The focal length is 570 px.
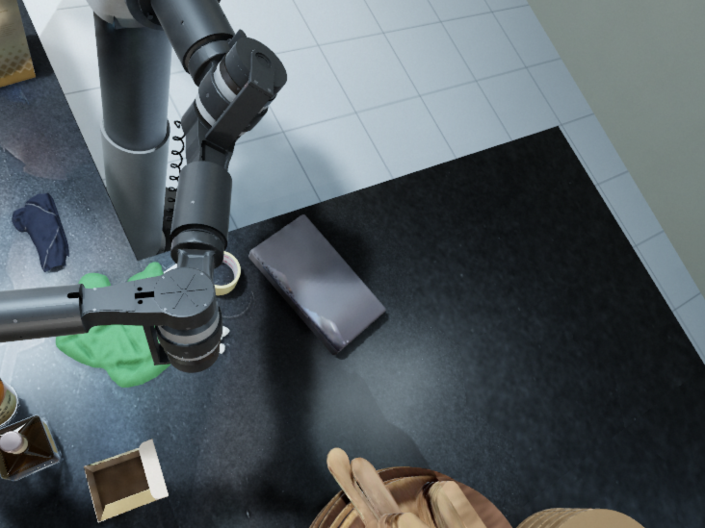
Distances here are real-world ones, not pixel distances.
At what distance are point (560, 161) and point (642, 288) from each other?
48.4 centimetres

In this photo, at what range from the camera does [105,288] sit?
0.686 meters

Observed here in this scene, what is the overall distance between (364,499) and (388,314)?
500 mm

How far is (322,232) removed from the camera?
147.3cm

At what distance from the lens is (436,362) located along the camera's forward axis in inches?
56.74

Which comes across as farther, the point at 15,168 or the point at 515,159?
the point at 515,159

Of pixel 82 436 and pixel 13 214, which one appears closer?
pixel 82 436

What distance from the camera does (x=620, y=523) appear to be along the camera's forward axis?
1247mm

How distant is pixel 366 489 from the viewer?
41.98 inches

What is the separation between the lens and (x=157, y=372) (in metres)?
1.207

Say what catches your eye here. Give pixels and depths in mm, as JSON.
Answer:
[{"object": "rectangular container", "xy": [303, 264], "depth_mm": 1375}, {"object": "dark blue cloth", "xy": [37, 217], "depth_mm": 1241}, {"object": "open box", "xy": [142, 477], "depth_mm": 1127}]

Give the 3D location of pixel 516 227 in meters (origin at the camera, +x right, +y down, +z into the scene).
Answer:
(0.491, -0.108, 1.697)

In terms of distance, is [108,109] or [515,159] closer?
[108,109]

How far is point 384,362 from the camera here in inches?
54.88

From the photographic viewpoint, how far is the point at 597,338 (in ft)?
5.394

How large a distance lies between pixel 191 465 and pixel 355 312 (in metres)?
0.500

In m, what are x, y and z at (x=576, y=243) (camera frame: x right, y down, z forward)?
(0.695, -0.061, 1.754)

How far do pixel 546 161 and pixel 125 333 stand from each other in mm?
1361
